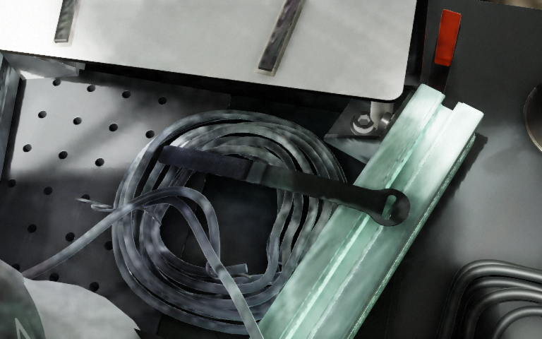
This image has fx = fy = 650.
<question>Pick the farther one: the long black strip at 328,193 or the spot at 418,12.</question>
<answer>the spot at 418,12</answer>
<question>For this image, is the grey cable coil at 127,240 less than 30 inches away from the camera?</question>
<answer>yes</answer>
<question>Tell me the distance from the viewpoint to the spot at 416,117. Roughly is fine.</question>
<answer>approx. 14 inches</answer>
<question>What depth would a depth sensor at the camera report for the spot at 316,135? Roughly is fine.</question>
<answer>approx. 16 inches</answer>
